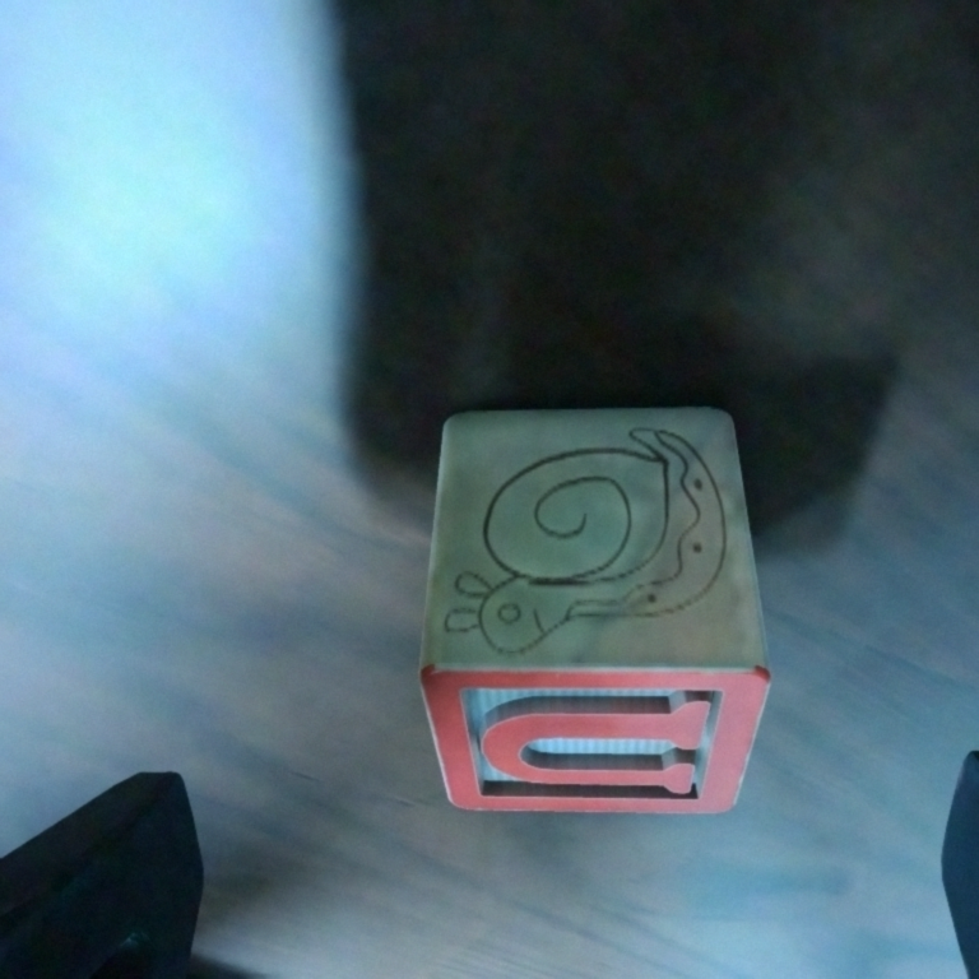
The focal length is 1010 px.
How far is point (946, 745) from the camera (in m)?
0.16
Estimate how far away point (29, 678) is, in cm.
15.4
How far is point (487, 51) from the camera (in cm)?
7.5
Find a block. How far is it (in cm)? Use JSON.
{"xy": [543, 630], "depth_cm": 8.6}
